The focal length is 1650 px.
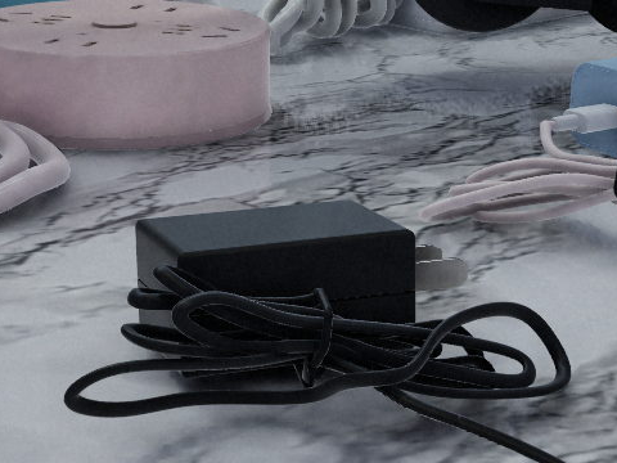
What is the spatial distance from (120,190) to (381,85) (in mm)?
162

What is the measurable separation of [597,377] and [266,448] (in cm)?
7.5

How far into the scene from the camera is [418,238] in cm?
41.9

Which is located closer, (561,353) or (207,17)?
(561,353)

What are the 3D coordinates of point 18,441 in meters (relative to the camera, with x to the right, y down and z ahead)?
(-0.053, 0.038, 0.299)

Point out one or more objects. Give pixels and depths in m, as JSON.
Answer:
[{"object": "usb plug", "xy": [613, 116], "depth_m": 0.486}, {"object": "pink round power strip", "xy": [39, 72], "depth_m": 0.492}]

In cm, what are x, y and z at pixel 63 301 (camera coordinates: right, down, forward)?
(-5.5, 1.6, 37.0)

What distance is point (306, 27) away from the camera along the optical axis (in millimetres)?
641

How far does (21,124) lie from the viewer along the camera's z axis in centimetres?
49.9

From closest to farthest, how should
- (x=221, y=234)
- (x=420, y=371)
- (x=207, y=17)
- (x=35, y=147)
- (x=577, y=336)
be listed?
(x=420, y=371) < (x=221, y=234) < (x=577, y=336) < (x=35, y=147) < (x=207, y=17)

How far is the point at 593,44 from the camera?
0.673 m

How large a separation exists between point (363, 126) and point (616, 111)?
0.086 m

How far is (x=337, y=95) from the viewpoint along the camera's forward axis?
1.884 feet

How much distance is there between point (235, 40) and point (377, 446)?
0.237m

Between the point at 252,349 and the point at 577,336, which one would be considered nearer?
the point at 252,349

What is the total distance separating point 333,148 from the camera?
1.654ft

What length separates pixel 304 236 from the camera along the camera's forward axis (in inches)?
12.80

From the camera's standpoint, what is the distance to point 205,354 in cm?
28.6
